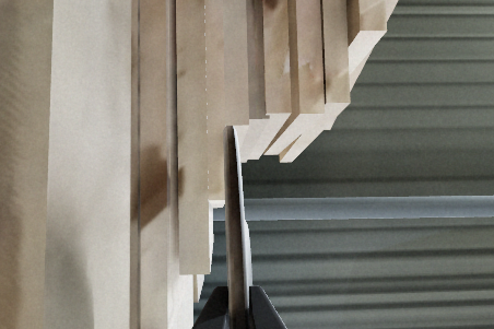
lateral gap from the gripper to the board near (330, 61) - right: 7 cm
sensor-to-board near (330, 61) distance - 33 cm
